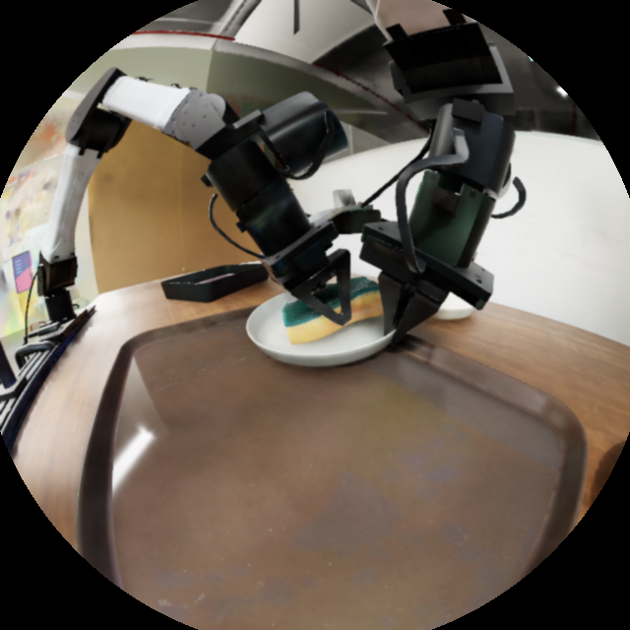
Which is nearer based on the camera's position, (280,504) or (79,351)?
(280,504)

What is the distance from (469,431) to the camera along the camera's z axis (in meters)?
0.115

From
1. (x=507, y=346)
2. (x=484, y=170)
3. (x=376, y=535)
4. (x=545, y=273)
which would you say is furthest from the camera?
(x=545, y=273)

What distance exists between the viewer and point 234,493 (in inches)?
3.49

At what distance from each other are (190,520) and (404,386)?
0.567 ft

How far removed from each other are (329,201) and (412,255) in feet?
2.202

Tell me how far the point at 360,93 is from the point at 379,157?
0.960ft

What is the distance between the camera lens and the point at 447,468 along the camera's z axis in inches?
3.72

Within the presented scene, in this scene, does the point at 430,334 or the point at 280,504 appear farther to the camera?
the point at 430,334

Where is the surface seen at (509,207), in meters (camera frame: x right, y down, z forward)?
(0.383, -0.212, 0.306)

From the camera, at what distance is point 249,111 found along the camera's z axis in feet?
3.309

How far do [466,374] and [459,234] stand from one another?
0.398ft

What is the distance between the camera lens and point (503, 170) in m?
0.089

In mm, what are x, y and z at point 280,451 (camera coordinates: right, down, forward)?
(-20, 80, 118)

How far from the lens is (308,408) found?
156mm

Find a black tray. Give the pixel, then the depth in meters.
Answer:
(181, 287), 0.440 meters

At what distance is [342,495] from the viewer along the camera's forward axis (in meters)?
0.089

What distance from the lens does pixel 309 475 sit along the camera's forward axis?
102 millimetres
